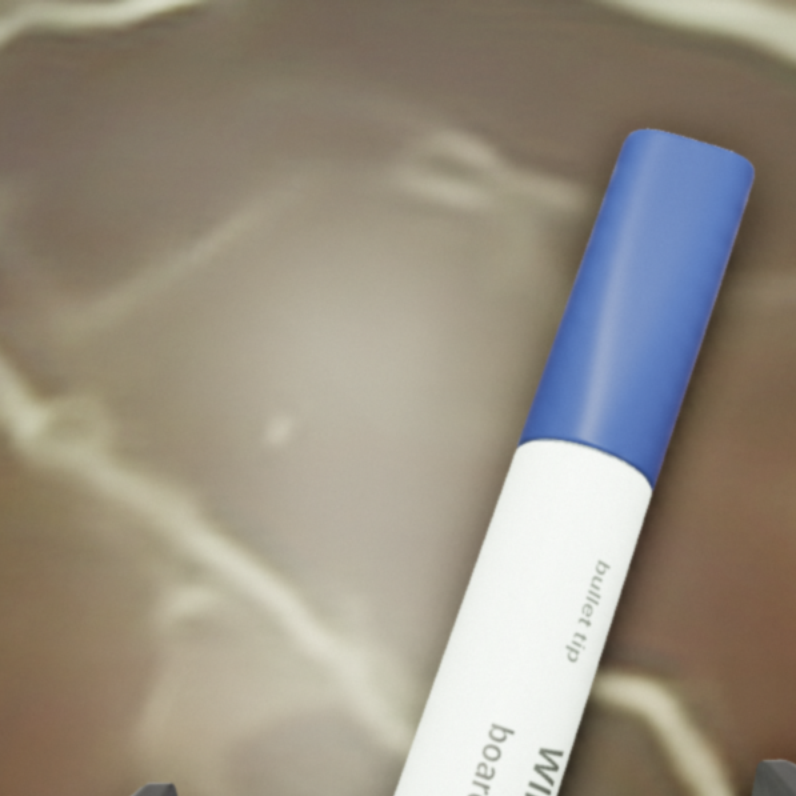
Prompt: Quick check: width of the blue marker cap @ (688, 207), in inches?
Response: 0.6 inches

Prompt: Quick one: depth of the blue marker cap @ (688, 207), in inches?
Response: 4.9 inches

